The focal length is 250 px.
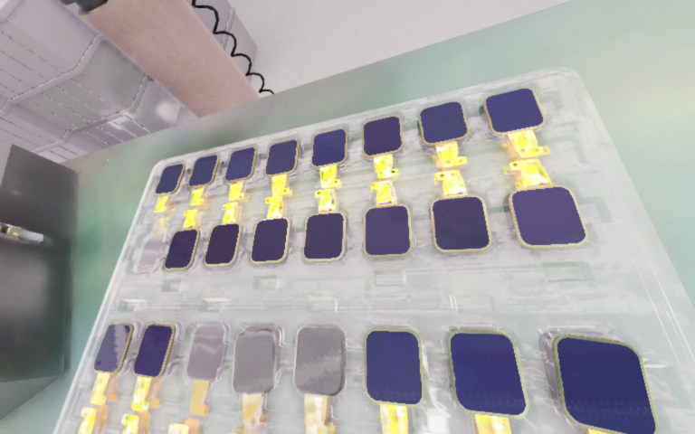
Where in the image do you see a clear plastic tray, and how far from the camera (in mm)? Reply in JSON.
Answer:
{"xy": [438, 297], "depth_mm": 156}

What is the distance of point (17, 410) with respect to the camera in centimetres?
24.9

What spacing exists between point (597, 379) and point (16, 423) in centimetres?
47.3

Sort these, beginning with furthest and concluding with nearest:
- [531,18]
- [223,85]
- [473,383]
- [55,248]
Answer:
[223,85] → [55,248] → [531,18] → [473,383]

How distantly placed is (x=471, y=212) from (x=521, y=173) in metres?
0.044

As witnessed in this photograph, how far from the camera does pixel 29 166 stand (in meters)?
0.340

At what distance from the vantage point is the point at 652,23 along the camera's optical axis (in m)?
0.195

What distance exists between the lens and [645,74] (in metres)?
0.182

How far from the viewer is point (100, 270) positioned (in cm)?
29.0

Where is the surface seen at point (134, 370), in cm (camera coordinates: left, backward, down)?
(17.6, -20.7, 12.7)

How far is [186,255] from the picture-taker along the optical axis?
23.7 cm

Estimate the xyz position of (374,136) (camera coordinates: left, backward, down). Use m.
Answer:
(-0.023, -0.220, -0.071)

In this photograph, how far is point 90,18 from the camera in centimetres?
40.7

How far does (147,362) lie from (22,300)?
17.1 centimetres

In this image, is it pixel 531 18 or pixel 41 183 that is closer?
pixel 531 18

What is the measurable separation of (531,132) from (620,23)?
0.134m

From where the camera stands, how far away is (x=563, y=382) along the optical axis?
124mm

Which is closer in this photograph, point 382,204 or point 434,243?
point 434,243
